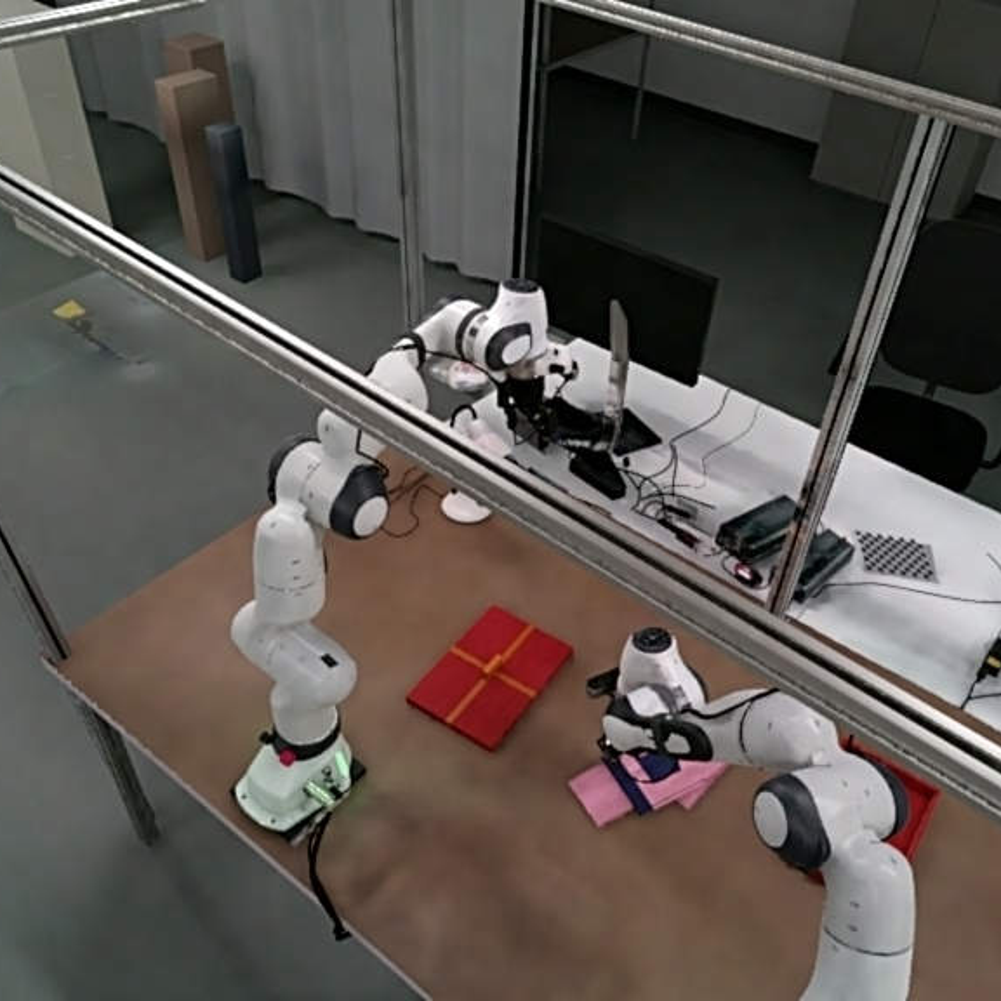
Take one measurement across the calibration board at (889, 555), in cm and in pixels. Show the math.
Real span ≈ 18.7 cm
Opposite edges: (862, 551), (934, 562)
Span in the image = sqrt((934 - 862)^2 + (562 - 551)^2) = 73 px
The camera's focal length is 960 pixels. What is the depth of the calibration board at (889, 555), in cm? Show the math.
Distance from the camera = focal length * real span / span in the image = 960 * 18.7 / 73 = 245.9 cm
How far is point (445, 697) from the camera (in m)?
2.03
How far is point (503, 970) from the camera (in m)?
1.64
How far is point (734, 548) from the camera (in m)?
2.44
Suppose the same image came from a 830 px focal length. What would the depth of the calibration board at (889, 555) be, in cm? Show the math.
Distance from the camera = focal length * real span / span in the image = 830 * 18.7 / 73 = 212.6 cm
